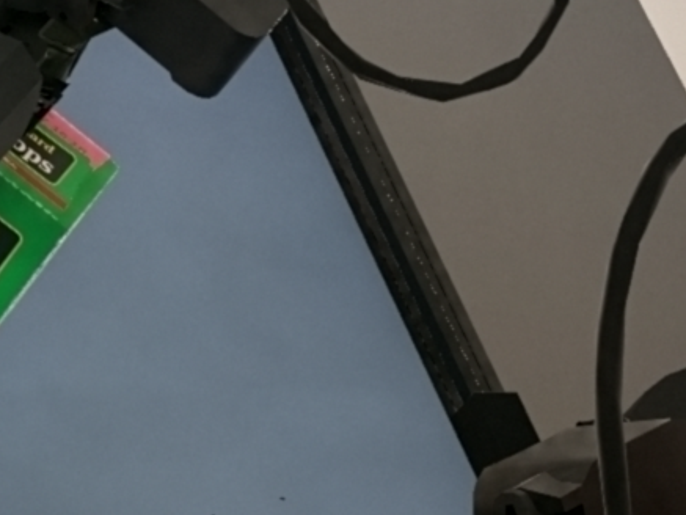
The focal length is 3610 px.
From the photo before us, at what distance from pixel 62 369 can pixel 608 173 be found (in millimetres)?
1665

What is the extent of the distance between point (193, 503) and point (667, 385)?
71.8cm

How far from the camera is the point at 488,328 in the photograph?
2801 millimetres

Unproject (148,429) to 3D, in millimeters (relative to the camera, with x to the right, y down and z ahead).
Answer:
(-75, 66, 1393)

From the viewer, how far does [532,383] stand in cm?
278.7

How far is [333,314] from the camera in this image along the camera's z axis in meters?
1.495

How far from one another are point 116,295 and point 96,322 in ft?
0.067

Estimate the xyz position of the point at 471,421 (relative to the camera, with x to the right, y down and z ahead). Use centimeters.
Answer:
(5.3, 6.7, 148.2)

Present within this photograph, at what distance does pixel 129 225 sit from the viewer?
57.56 inches

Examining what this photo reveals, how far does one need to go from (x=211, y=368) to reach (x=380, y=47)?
5.051 ft

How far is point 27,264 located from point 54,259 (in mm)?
247

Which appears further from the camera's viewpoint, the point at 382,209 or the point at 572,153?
the point at 572,153

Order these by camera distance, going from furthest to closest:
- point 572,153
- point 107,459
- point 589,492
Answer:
1. point 572,153
2. point 107,459
3. point 589,492

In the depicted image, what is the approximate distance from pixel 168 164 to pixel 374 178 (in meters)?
0.094

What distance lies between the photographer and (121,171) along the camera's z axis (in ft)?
4.857

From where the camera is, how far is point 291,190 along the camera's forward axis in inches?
60.29

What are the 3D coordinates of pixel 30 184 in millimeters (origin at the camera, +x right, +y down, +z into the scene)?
(-101, -24, 1167)

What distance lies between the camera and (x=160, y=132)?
1.510 metres

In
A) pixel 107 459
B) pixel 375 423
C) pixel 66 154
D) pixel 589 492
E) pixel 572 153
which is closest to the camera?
pixel 589 492

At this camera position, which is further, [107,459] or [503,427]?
[503,427]

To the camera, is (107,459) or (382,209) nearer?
(107,459)

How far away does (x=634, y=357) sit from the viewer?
2877 millimetres

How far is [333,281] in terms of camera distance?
150.8cm
